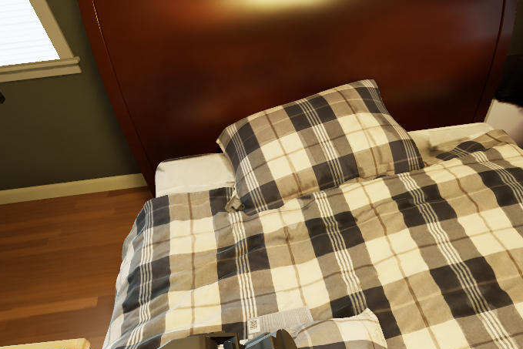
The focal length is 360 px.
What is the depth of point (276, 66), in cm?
148.2
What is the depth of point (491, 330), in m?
0.901
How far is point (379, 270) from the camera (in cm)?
104.5
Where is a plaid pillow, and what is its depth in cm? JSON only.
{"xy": [373, 144], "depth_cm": 133.8}
